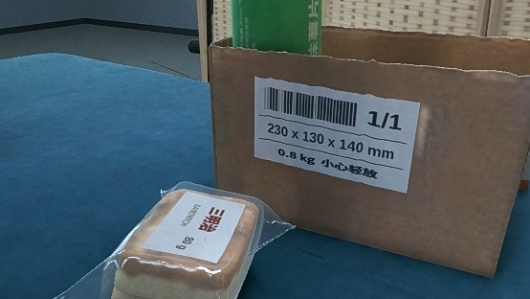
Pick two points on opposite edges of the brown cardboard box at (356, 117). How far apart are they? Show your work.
Real size ≈ 23.2 cm
Opposite edges: (209, 81), (526, 160)
Size in pixels = √((526 − 209)² + (160 − 81)²) = 327 px
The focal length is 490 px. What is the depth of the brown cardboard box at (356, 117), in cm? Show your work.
Distance = focal length × real size ÷ size in pixels = 490 × 23.2 ÷ 327 = 34.8 cm
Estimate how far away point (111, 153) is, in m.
0.547
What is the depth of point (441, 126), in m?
0.317
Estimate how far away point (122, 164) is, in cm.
52.0
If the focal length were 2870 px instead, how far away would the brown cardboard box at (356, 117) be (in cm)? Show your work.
Distance = focal length × real size ÷ size in pixels = 2870 × 23.2 ÷ 327 = 203.6 cm
